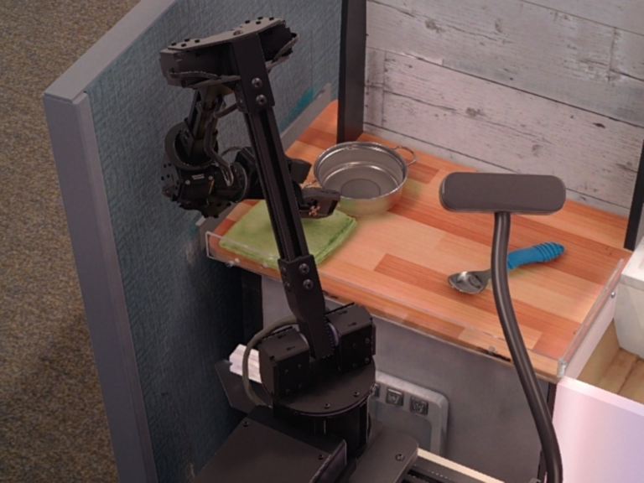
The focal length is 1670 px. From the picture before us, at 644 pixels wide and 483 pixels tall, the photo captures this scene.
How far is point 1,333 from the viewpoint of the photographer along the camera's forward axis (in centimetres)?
236.7

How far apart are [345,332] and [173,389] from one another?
0.455 meters

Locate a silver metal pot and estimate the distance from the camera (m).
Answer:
(376,164), 1.799 m

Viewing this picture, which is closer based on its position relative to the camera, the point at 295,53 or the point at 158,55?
the point at 158,55

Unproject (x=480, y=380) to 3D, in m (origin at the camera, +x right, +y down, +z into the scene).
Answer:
(0.156, 0.137, 1.651)

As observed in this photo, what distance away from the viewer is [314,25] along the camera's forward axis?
189.1 cm

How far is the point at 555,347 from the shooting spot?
159.7 cm

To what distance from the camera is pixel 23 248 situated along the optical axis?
2502mm

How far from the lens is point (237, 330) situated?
1916 millimetres

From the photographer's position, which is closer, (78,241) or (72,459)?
(78,241)

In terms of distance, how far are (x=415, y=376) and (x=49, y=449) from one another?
695 millimetres

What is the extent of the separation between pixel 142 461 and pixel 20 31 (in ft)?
4.397

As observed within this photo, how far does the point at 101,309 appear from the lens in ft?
5.413

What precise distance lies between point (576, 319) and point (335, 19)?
0.512m

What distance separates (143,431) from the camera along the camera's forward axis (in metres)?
1.762

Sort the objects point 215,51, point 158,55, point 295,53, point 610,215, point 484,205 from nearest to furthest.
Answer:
point 484,205 → point 215,51 → point 158,55 → point 610,215 → point 295,53

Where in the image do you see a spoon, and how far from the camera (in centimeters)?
(547, 252), 168.3 centimeters

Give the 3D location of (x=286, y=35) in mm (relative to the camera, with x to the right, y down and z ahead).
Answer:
(-29, -169, 1373)

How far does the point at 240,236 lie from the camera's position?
170.4 centimetres
